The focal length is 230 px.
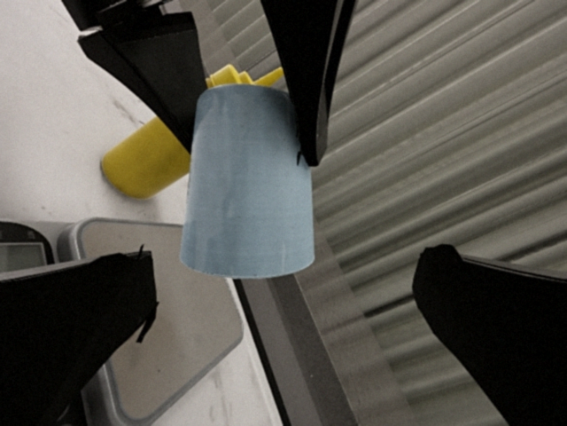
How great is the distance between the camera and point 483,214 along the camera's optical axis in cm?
76.7

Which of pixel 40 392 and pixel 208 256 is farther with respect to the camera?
pixel 208 256

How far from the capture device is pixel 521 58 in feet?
2.729

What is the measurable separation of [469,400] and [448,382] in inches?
3.76

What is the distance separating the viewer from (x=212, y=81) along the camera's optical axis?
0.666ft

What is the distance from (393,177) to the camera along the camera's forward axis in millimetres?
907

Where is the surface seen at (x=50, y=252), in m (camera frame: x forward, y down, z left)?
(0.143, 0.025, 0.146)

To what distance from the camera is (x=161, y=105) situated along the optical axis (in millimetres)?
112

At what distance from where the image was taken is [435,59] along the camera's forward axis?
909 mm

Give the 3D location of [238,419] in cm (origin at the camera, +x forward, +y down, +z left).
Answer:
(23.6, 21.3, 4.6)

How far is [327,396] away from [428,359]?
0.726 meters

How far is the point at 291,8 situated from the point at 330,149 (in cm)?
101.7

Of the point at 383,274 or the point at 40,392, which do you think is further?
the point at 383,274

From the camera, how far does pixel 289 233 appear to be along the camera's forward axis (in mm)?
103

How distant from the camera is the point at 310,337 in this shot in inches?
11.48

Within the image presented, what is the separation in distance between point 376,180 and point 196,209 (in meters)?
0.926

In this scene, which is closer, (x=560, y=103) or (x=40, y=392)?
(x=40, y=392)
